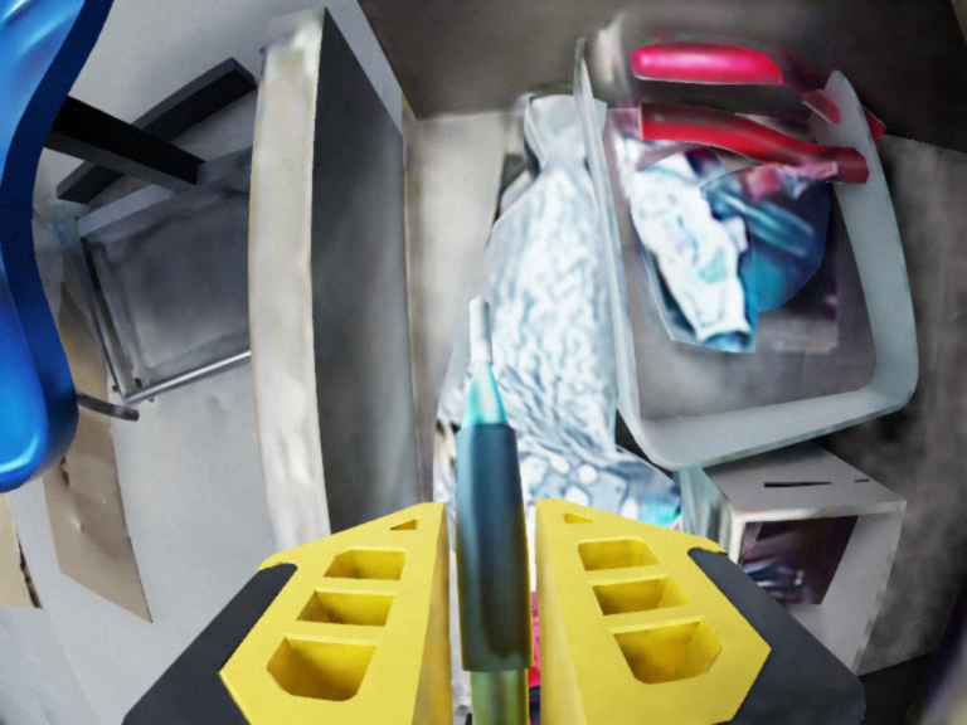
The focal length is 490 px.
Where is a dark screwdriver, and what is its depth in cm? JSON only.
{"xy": [504, 551], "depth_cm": 8.1}
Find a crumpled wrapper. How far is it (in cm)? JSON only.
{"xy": [670, 236], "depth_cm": 19.4}
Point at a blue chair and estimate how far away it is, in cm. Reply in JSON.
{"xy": [59, 35], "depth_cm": 14.5}
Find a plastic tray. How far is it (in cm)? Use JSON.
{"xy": [696, 438], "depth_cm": 18.8}
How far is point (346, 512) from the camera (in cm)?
13.4
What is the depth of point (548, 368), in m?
0.193
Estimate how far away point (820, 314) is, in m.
0.204
